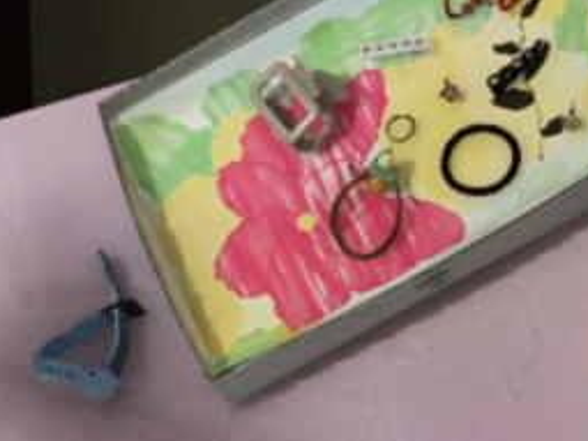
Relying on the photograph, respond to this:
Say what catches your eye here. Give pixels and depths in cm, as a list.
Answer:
- open box tray [247, 264]: 174.2 cm
- red cord bracelet [464, 10]: 176.1 cm

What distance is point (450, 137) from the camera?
68.13 inches

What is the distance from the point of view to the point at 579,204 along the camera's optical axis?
166.4cm

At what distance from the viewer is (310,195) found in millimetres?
1749

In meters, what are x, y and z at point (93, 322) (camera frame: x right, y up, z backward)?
(-0.143, -0.072, -1.750)

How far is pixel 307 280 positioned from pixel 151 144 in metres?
0.18

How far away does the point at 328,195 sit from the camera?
68.66 inches

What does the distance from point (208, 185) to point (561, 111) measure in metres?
0.27

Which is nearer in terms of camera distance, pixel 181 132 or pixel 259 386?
pixel 259 386

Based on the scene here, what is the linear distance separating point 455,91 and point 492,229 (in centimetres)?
12.2

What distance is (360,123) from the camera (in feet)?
5.77

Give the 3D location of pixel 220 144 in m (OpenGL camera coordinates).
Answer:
(-0.054, 0.056, -1.792)

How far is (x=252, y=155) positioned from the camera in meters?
1.78

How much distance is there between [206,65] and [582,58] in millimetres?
281

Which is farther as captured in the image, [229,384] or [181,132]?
[181,132]

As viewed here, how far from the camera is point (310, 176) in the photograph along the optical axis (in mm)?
1755

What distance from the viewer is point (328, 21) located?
70.80 inches
